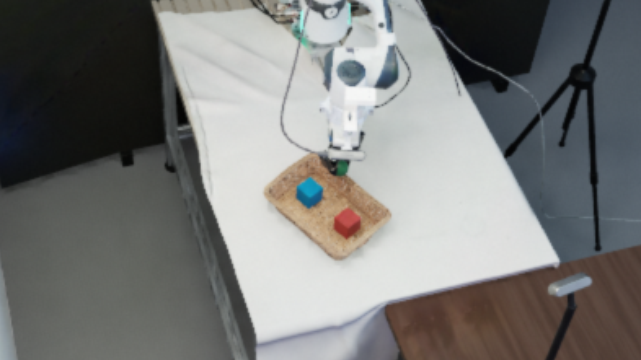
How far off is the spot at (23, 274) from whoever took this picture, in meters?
~3.73m
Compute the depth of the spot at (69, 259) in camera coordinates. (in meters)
~3.77m
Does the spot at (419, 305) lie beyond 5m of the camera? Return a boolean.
False
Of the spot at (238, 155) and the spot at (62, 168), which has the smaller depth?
The spot at (238, 155)
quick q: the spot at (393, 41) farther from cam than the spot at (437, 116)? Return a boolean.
False
